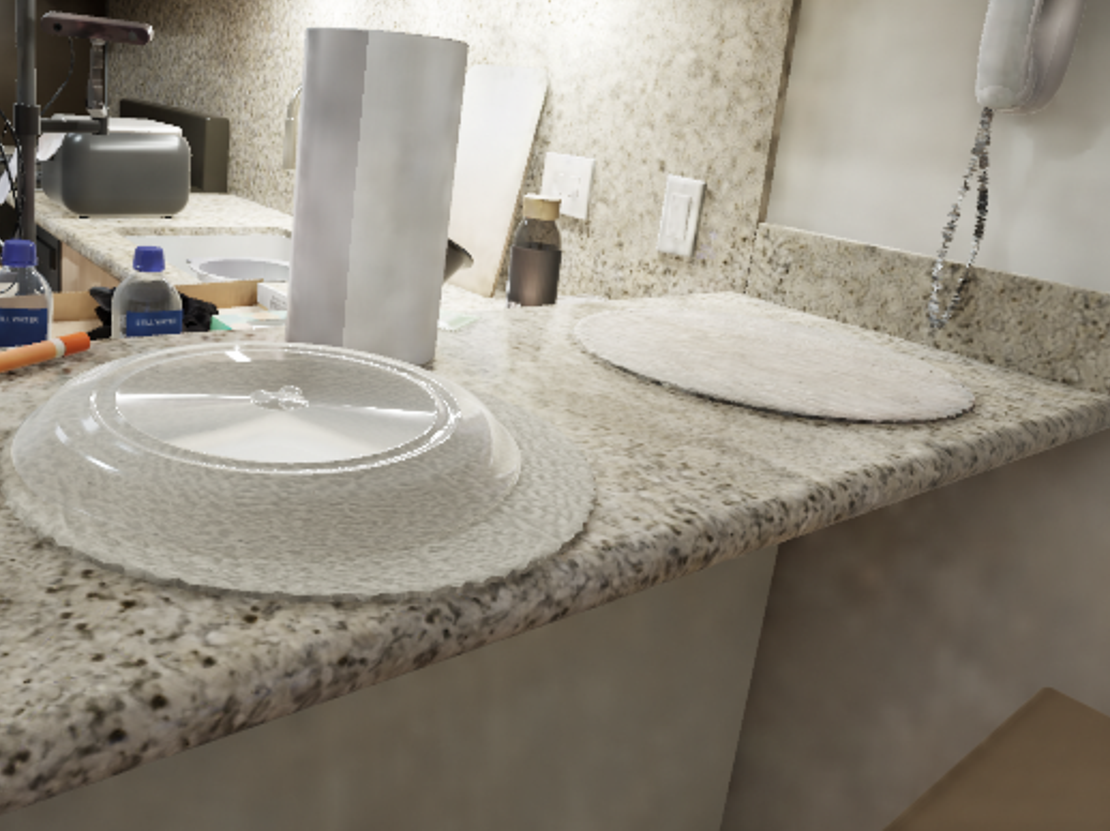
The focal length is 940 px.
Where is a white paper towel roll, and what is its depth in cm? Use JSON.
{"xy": [373, 82], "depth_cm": 75.3}
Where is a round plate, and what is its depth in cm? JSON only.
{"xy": [185, 452], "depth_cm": 53.1}
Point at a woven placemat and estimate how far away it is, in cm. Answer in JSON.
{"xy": [521, 538], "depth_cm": 52.6}
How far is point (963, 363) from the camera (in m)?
1.057
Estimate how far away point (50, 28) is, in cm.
152.9
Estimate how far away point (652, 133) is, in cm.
144.3
